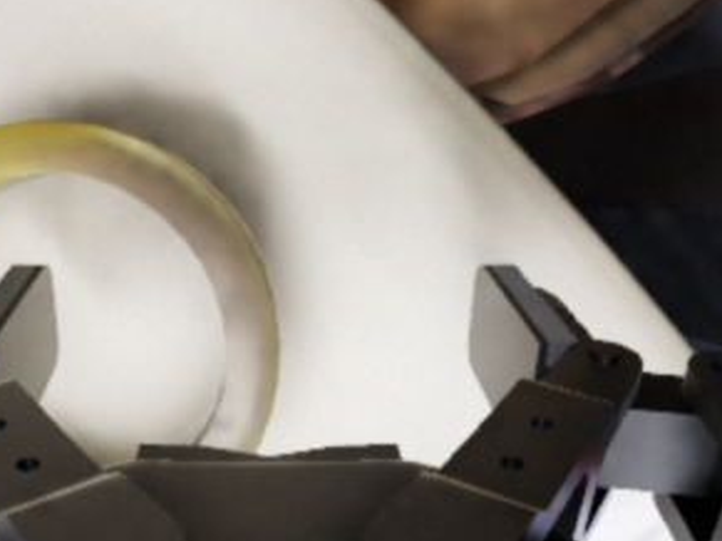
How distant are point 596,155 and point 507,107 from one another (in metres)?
0.325

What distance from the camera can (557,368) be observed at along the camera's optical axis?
10.9 centimetres

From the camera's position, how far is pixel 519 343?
0.127 meters

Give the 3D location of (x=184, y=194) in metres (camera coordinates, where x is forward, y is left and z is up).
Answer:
(0.143, 0.033, 0.014)

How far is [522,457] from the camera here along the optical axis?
3.13 inches

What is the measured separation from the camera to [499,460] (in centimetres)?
7.9

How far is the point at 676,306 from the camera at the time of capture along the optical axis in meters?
0.540

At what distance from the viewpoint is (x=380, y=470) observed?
8.7 cm

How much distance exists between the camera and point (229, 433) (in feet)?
0.488

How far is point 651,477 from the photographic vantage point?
0.364ft

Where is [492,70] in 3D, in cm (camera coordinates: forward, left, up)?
(49.4, -8.8, 12.8)

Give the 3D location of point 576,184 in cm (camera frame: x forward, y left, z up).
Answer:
(57.9, -16.5, 6.2)

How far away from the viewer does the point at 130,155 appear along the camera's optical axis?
140mm
